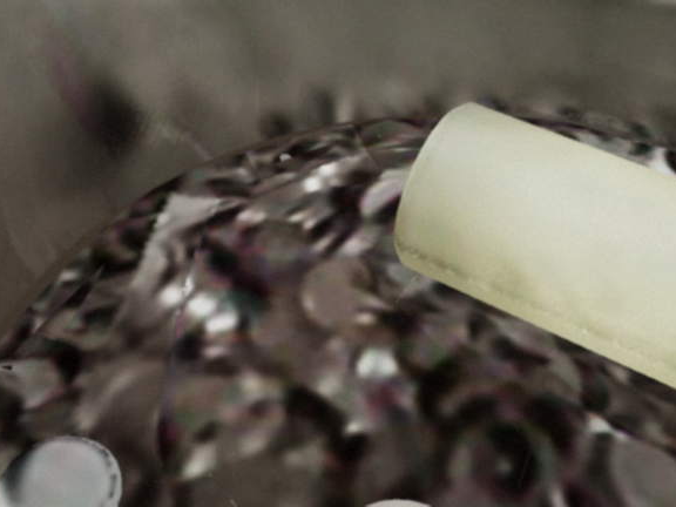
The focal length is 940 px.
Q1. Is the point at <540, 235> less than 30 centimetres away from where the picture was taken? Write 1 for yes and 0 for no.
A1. 1

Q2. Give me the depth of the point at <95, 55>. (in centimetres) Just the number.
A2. 17.9

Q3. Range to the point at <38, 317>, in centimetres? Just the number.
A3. 18.7

